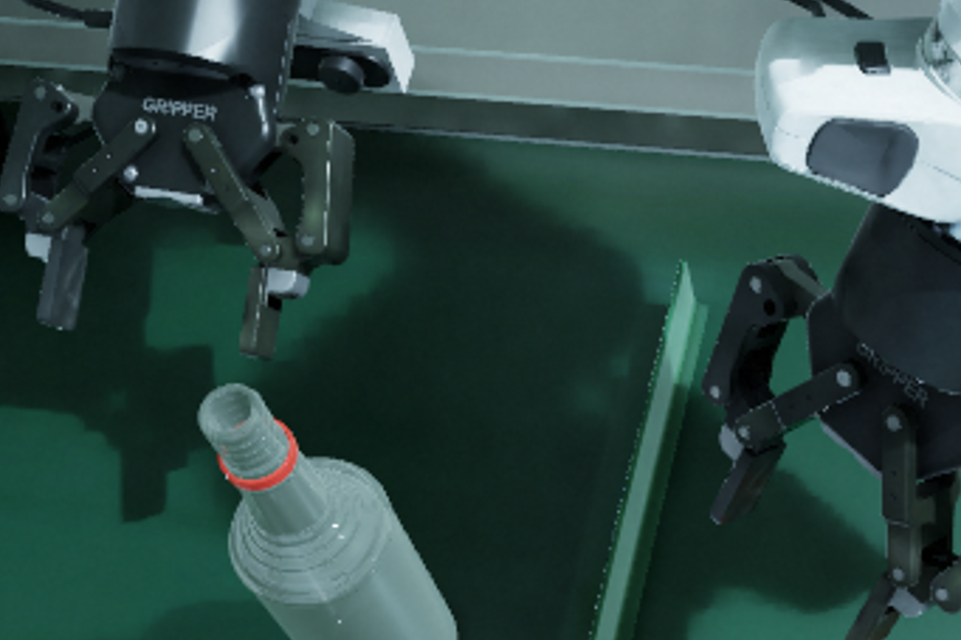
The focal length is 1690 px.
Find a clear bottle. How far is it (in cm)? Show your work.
Pixel: (339, 601)
Edge pixels: (256, 597), (385, 491)
Apparent span = √((385 - 256)² + (597 - 491)²) = 167 px
Physical span ≈ 6.8 cm
Distance from the camera = focal length × physical span / apparent span = 1690 × 6.8 / 167 = 68.8 cm
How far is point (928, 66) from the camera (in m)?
0.509
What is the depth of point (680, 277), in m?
0.856
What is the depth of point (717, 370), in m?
0.632
